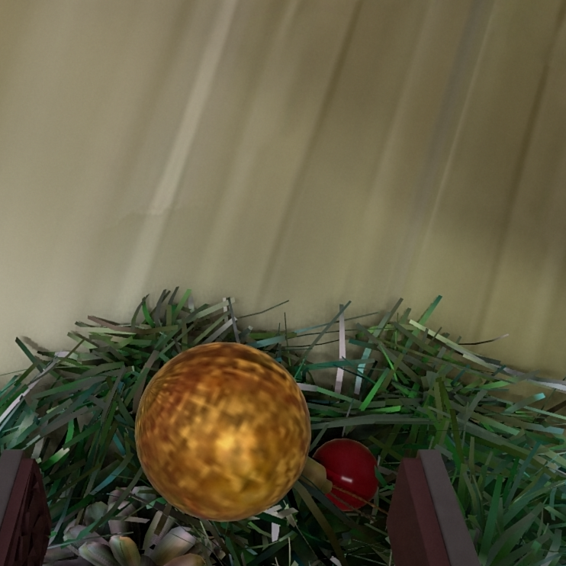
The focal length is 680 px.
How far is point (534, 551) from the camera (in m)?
0.148
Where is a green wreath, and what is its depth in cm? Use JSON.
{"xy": [88, 535], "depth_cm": 15.8}
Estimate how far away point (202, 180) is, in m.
0.215
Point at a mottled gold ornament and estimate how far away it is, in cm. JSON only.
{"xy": [204, 400], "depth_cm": 13.5}
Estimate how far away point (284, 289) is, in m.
0.215
